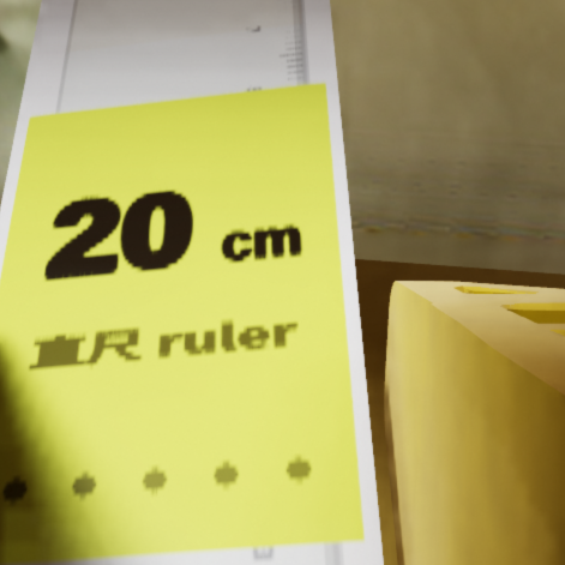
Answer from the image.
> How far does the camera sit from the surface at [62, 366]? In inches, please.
3.3
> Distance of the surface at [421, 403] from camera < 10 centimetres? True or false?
true
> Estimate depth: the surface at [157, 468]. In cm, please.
7.6
